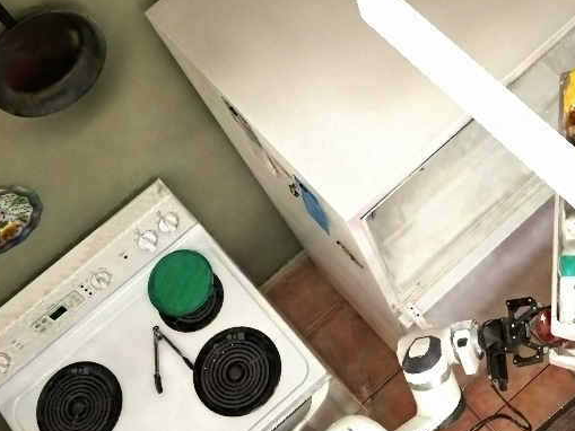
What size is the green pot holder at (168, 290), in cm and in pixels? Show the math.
True span ≈ 19.6 cm
Opposite edges: (154, 307), (206, 259)
Span in pixels = √((206 - 154)² + (307 - 259)²) = 71 px
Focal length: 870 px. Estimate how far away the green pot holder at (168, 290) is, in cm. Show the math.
Distance = focal length · true span / span in pixels = 870 · 19.6 / 71 = 240.2 cm
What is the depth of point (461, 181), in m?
2.149
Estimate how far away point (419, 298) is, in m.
2.119
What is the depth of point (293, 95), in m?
1.707
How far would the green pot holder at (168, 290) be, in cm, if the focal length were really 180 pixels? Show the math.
Distance = focal length · true span / span in pixels = 180 · 19.6 / 71 = 49.7 cm
